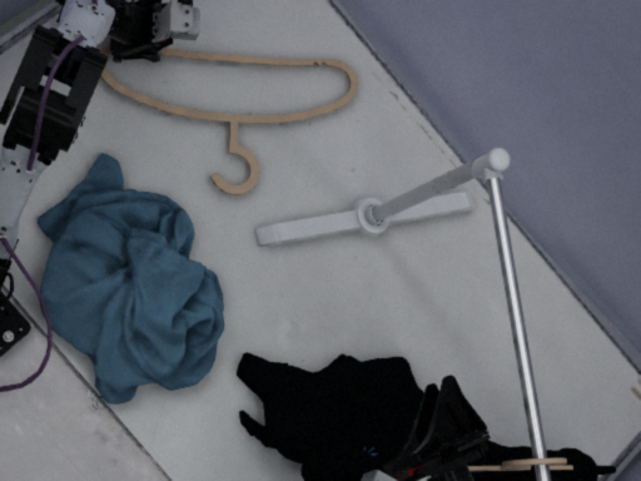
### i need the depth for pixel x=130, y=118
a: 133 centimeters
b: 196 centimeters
b

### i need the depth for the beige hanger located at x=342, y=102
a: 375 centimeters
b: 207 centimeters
b

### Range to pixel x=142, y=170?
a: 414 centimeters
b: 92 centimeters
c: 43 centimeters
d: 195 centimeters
d

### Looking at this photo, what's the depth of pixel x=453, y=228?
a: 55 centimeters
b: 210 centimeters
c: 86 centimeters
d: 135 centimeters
b

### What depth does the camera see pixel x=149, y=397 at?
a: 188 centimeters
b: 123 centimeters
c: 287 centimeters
a

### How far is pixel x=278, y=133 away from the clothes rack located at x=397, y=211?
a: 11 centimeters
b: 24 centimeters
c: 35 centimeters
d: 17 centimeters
b

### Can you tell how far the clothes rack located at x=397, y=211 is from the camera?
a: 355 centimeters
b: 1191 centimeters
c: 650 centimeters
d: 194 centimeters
d

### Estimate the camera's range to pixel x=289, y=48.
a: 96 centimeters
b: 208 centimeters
b

